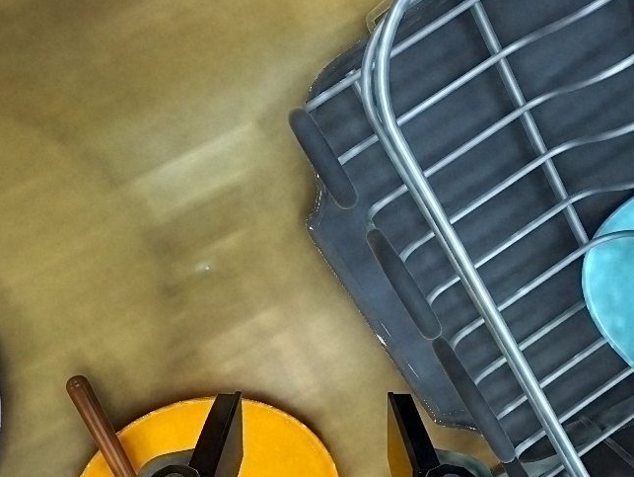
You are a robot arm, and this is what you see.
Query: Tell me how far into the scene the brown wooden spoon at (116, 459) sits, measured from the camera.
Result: The brown wooden spoon at (116, 459) sits about 27.7 centimetres away.
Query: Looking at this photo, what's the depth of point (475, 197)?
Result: It's about 27.4 centimetres away.
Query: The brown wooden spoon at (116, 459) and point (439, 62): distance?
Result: Best guess: 29.9 centimetres.
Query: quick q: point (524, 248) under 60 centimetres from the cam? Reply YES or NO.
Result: YES.
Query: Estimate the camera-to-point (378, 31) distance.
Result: I'd estimate 18.5 centimetres.
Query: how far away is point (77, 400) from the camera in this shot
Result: That's 26.4 centimetres.
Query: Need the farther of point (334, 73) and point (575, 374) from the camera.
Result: Point (575, 374) lies farther out.
